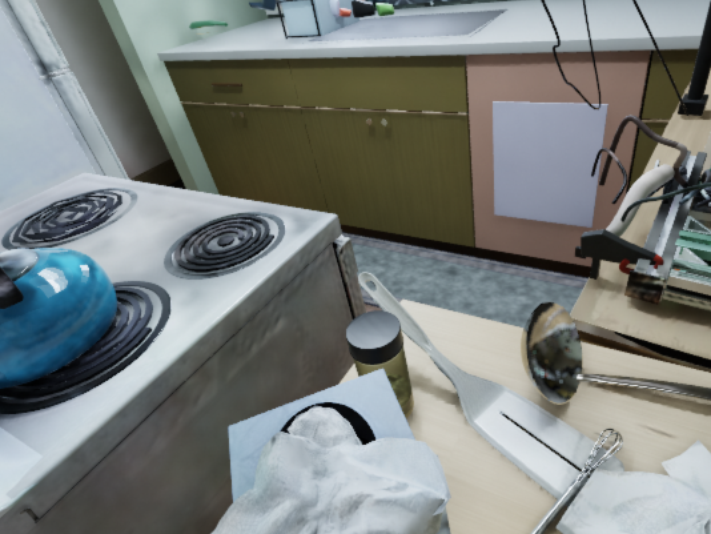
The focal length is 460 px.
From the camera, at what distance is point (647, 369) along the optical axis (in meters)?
0.427

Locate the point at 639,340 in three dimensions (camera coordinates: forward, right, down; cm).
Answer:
(55.2, 37.1, 9.6)

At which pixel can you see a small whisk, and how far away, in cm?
(567, 497), 34.0 cm

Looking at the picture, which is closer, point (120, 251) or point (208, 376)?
point (208, 376)

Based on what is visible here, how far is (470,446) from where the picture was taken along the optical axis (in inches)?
16.00

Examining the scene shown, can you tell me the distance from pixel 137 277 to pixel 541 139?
1.425 m

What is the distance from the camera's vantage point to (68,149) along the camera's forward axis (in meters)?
1.244

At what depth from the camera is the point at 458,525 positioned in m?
0.355

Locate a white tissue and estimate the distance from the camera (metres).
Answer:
[373, 508], 0.238 metres

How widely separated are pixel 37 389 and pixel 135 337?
4.50 inches

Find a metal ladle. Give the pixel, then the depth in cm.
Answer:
(539,350), 44.6 cm

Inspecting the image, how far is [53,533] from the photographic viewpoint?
1.649 feet

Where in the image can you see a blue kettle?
[40,340]

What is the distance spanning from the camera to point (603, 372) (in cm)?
43.6

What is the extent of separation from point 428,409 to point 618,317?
30.4cm

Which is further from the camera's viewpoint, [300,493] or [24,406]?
[24,406]

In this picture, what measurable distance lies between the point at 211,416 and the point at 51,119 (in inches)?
37.14

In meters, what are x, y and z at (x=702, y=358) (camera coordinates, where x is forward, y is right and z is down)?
(0.510, 0.426, 0.113)

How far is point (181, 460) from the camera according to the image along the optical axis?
62.1cm

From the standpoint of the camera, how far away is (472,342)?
1.665ft

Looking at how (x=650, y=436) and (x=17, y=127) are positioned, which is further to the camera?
(x=17, y=127)
